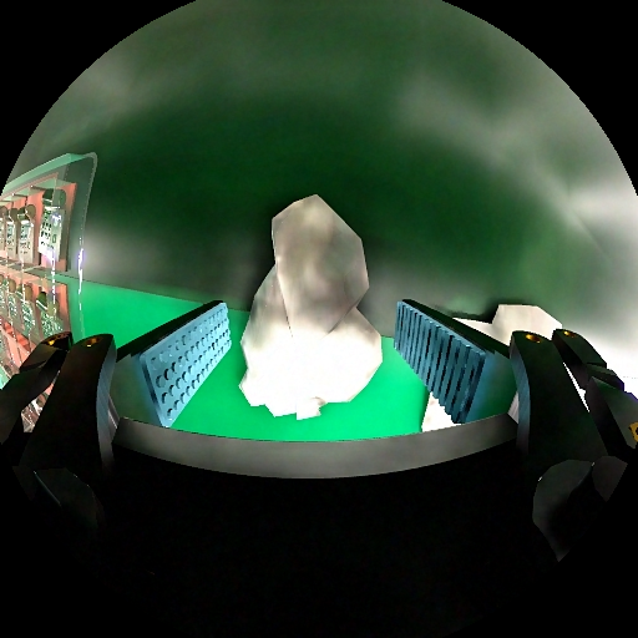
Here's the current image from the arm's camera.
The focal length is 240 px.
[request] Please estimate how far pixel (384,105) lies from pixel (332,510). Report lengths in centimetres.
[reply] 17.1 centimeters
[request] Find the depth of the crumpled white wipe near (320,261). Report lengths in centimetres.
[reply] 9.6 centimeters
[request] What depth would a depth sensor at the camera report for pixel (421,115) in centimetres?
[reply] 9.8 centimeters
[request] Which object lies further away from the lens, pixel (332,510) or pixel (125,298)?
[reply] pixel (125,298)
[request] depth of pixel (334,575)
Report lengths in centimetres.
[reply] 0.9 centimeters
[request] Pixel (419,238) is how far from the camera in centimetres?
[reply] 12.1 centimeters
